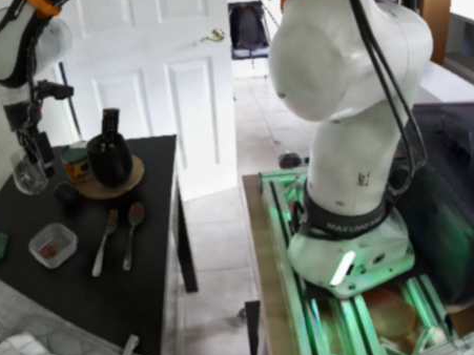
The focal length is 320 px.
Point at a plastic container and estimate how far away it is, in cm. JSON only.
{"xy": [67, 235], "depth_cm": 58.3}
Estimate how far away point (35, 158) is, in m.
0.657
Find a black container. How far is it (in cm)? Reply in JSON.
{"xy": [107, 174], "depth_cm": 67.2}
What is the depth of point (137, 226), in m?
0.620
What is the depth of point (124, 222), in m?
0.632
